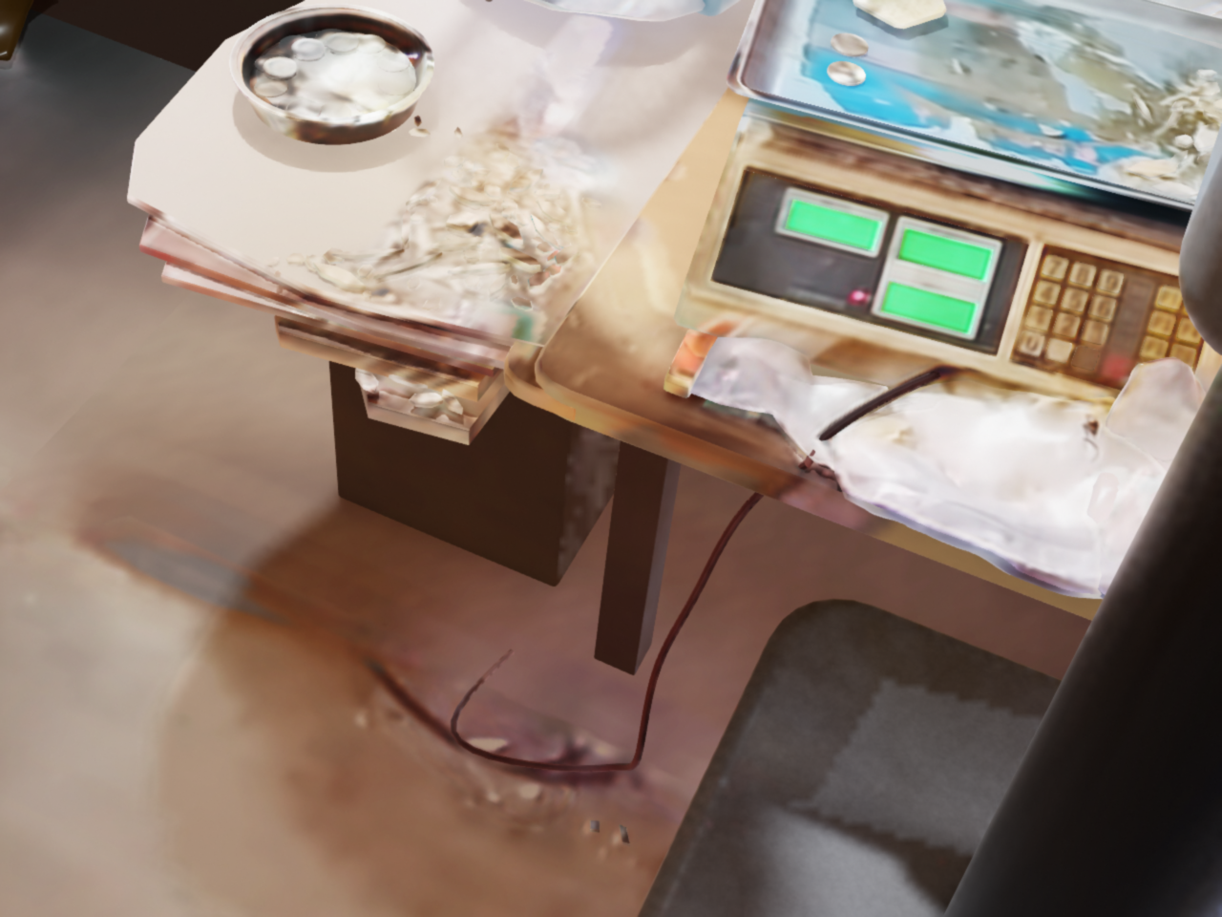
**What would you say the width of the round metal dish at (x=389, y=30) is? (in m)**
0.15

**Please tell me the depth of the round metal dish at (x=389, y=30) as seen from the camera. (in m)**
1.23

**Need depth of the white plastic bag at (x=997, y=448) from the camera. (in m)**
0.98

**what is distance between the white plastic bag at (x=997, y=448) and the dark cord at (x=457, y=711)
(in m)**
0.58

